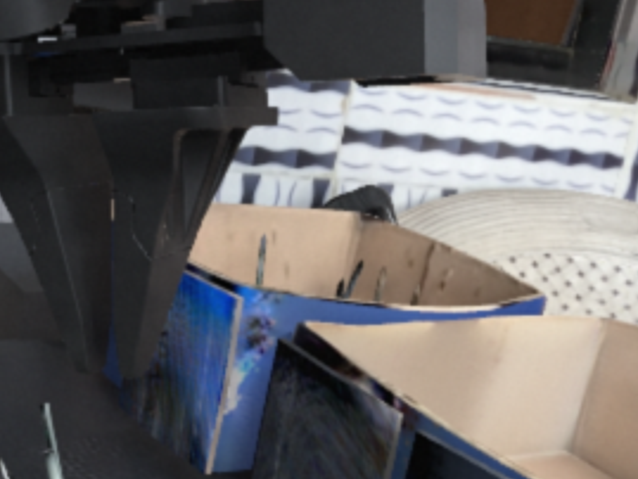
- extra depth of pixel (575, 15) over pixel (361, 240): 65.2 cm
- sensor-to-cardboard box seen at (511, 473) distance: 30.3 cm
- camera-to-pixel (598, 200) distance: 115.6 cm
- distance from camera to pixel (195, 458): 40.4 cm
- real distance the cardboard box seen at (511, 473) to pixel (115, 392): 21.0 cm
